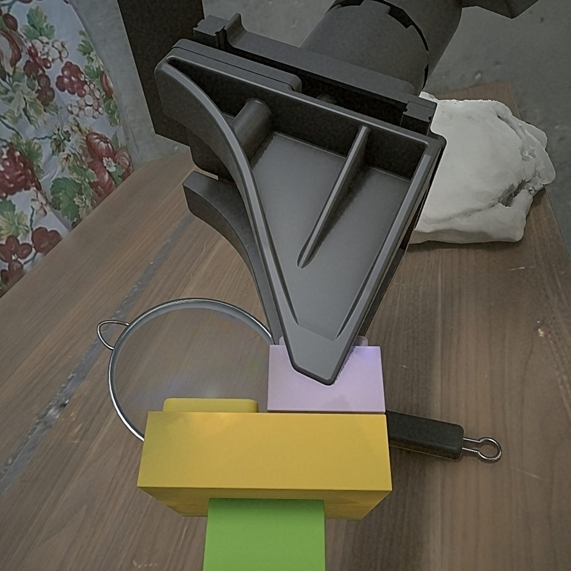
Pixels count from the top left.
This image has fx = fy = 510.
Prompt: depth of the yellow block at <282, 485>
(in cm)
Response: 12.7 centimeters.

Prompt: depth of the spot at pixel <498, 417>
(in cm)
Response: 34.0 centimeters.

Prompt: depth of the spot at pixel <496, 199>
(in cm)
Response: 46.9 centimeters.

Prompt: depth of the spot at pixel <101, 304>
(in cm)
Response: 63.6 centimeters.

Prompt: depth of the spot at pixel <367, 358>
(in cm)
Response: 14.4 centimeters.

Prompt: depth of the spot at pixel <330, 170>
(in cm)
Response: 17.1 centimeters.

